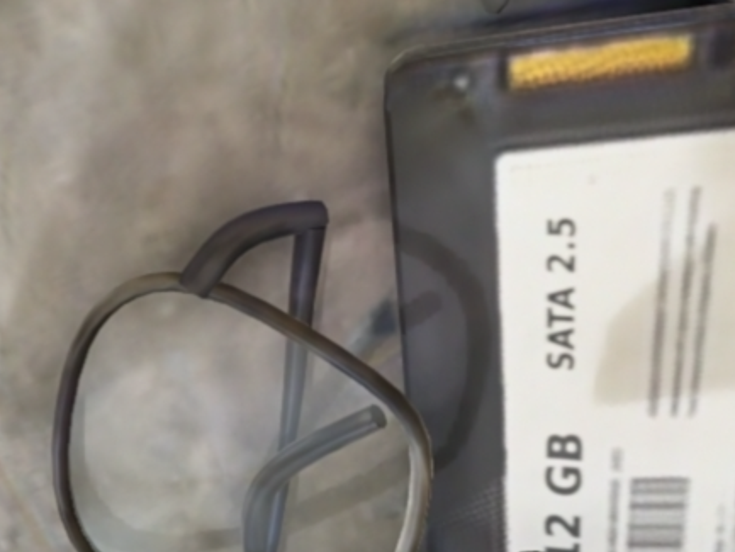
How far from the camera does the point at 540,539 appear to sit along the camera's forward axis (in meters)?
0.145

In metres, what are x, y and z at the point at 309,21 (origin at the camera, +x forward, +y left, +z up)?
(0.106, 0.007, 0.029)

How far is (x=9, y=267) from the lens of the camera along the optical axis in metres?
0.103

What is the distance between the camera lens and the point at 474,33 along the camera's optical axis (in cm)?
11.5

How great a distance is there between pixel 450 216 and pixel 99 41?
0.048 metres

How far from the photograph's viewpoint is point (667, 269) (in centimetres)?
12.1

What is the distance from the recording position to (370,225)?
0.396 feet

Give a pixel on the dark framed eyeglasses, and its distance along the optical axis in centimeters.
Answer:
[262, 498], 11.8 centimeters

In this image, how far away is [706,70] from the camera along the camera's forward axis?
109mm

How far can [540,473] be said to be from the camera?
0.455ft

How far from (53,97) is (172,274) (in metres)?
0.026

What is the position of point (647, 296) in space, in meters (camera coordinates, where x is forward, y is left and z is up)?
(0.123, -0.034, -0.003)

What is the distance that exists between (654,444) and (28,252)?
8.8 cm

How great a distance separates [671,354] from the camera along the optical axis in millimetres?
128

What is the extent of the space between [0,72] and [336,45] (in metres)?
0.039
